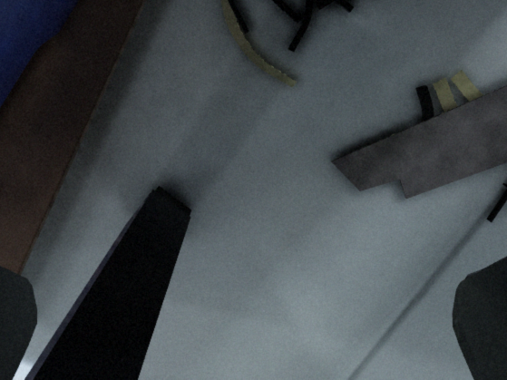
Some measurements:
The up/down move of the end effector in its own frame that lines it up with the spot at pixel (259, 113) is 4in down.
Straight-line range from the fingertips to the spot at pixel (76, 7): 14in.
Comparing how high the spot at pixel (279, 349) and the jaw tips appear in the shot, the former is lower.
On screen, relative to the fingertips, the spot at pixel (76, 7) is higher.
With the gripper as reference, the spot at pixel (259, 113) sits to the right.
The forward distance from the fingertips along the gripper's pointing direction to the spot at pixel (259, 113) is 15in.
